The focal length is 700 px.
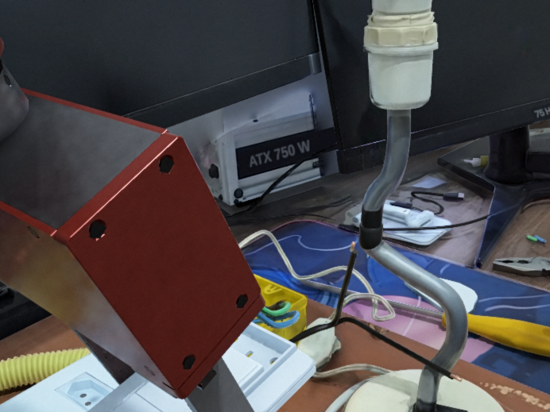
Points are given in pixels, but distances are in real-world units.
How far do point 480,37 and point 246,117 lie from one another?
274 mm

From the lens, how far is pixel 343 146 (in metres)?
0.689

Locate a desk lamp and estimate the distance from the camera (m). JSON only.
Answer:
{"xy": [406, 42], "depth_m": 0.371}

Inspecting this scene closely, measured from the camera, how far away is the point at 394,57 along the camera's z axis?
0.376 m

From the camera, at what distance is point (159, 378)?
214 mm

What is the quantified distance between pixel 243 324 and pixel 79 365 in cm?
29.7

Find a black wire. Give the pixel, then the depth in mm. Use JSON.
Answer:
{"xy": [451, 375], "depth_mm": 443}

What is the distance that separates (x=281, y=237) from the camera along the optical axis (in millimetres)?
798

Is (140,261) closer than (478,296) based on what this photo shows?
Yes

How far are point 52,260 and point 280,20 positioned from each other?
50.2 cm

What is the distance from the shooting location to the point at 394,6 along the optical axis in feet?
1.212

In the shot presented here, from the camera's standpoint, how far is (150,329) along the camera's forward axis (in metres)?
0.198

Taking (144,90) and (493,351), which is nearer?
(144,90)

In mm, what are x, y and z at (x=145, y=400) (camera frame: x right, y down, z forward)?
(-63, 94, 337)

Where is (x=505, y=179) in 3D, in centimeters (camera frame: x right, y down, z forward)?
(28.7, -3.4, 87.9)

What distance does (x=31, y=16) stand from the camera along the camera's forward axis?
46.3 cm

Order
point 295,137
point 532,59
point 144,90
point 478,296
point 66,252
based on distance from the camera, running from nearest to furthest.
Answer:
point 66,252 < point 144,90 < point 478,296 < point 532,59 < point 295,137

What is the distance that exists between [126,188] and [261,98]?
2.183ft

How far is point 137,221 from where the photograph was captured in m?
0.184
